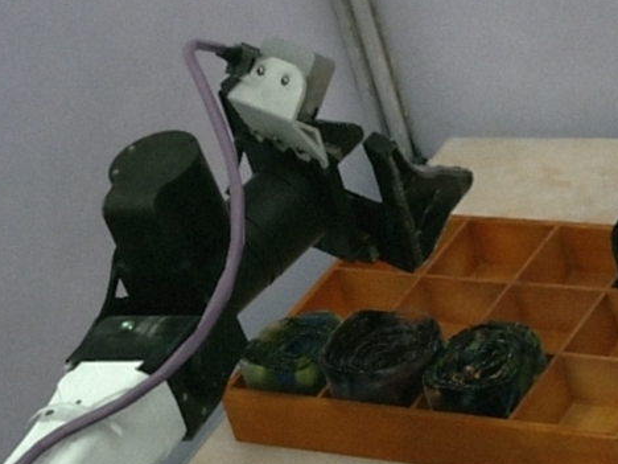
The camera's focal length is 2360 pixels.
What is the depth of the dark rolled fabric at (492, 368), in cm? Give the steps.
True size ≈ 8.6 cm
Opposite edges: (428, 361), (541, 374)
Apparent size = √((541 − 428)² + (374 − 361)²) = 114 px
Depth = focal length × true size / apparent size = 2360 × 8.6 / 114 = 178.0 cm
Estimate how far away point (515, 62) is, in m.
2.119
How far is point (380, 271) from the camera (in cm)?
192.6
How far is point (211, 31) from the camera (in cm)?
197.4
